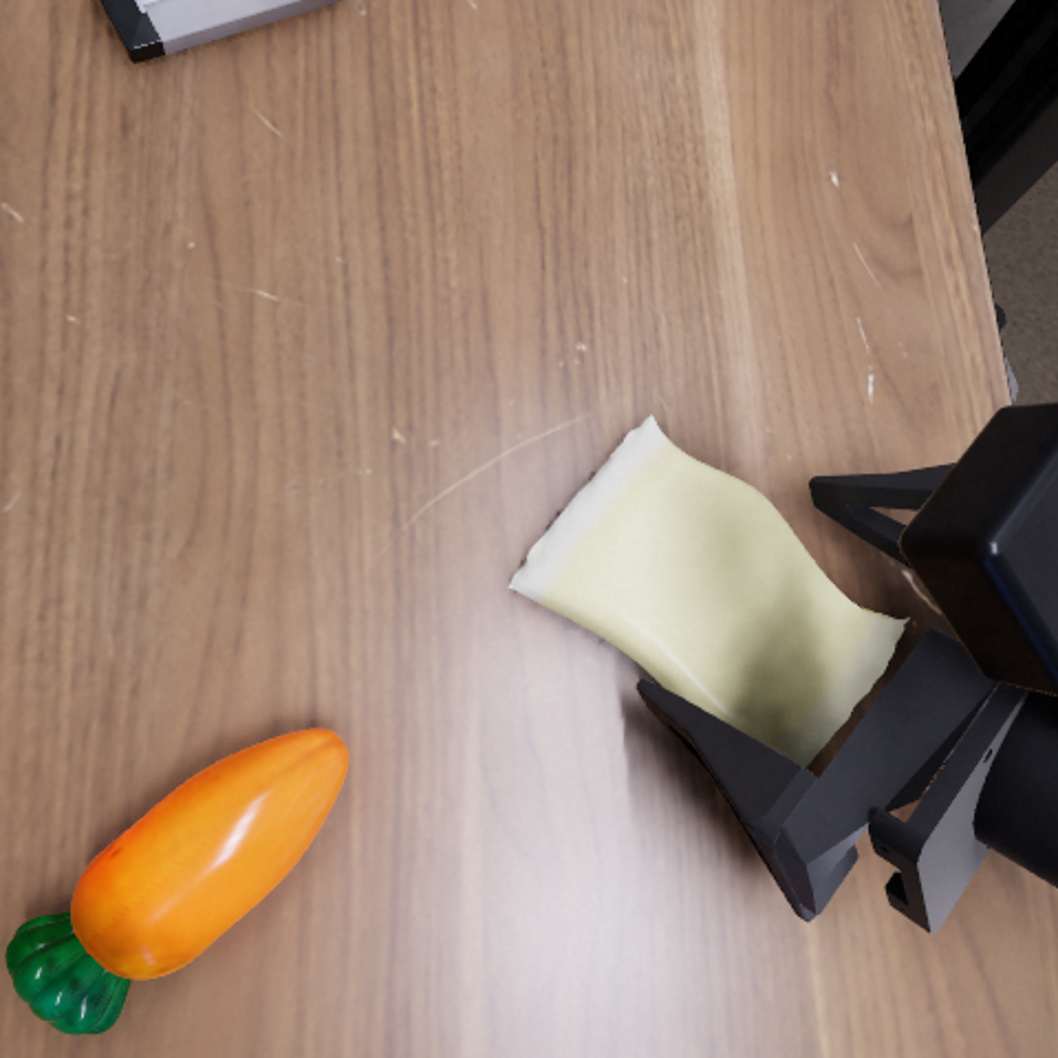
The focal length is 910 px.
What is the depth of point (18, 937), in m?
0.225
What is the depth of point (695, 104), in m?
0.373
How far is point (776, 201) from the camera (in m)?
0.369
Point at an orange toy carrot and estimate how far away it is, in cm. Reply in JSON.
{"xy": [230, 818], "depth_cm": 23.4}
